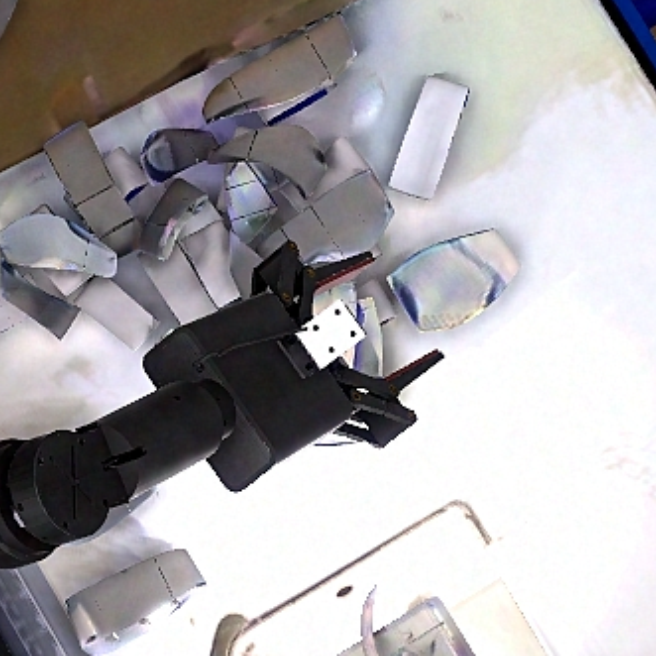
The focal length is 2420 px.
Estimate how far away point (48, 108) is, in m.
1.660
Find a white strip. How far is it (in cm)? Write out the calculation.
Position in the image: (423, 149)
Edge pixels: (408, 195), (449, 81)
Apparent size = √((449 − 408)² + (195 − 81)²) = 121 px
Physical size ≈ 8.4 cm
Depth = focal length × physical size / apparent size = 2420 × 8.4 / 121 = 168.0 cm
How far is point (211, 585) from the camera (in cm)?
164.5
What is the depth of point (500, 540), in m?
1.656
